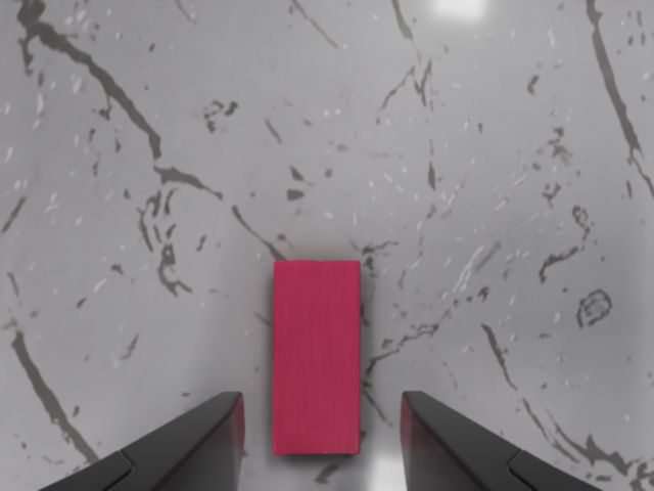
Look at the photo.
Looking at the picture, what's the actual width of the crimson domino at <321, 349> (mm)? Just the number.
20
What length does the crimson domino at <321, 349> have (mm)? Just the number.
43
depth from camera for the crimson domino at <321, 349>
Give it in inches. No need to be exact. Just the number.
6
